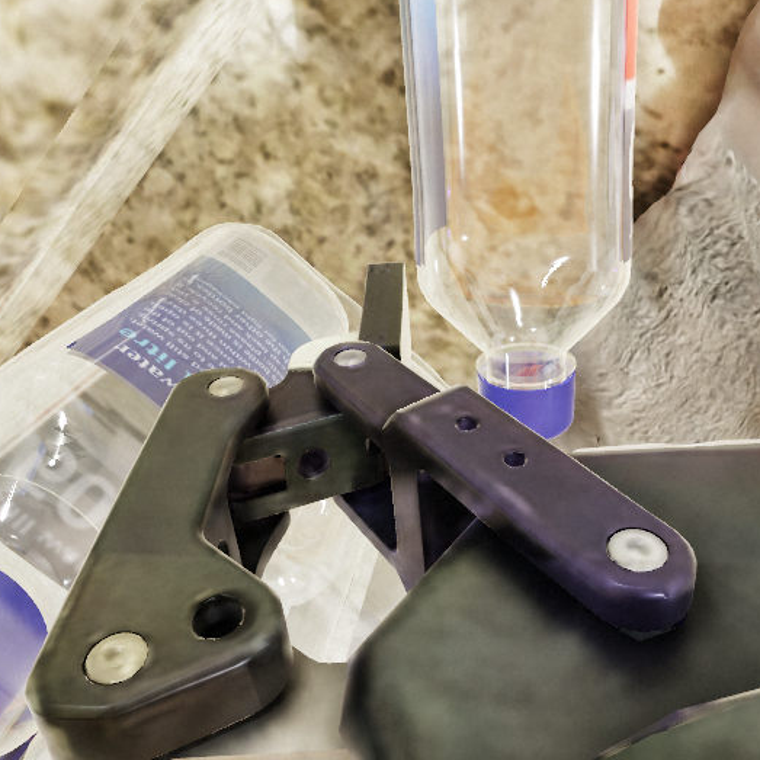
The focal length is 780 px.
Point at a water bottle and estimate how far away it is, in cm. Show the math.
Pixel: (519, 275)
Endpoints: (410, 156), (633, 156)
Span in pixels = 633 - 410 = 223 px
Real span ~ 5.8 cm
Depth = focal length * real span / span in pixels = 780 * 5.8 / 223 = 20.3 cm
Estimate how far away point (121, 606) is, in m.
0.077
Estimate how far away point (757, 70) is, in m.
0.213
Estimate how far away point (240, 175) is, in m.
0.271
